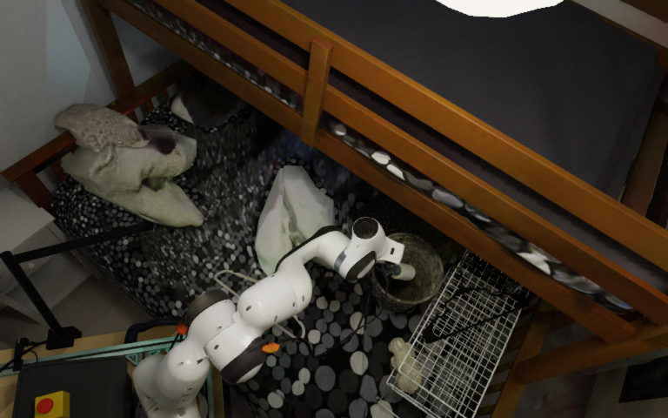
The range from the camera to the black clothes hanger at (524, 302) is 141 centimetres.
Point (116, 347) sits 144 centimetres from the camera.
Of point (429, 290) and point (400, 64), the one nearer the lens is point (400, 64).
Measured from the camera, point (626, 59) is 131 centimetres away.
Between point (396, 95) and point (364, 396), the more distant from the lens is point (364, 396).
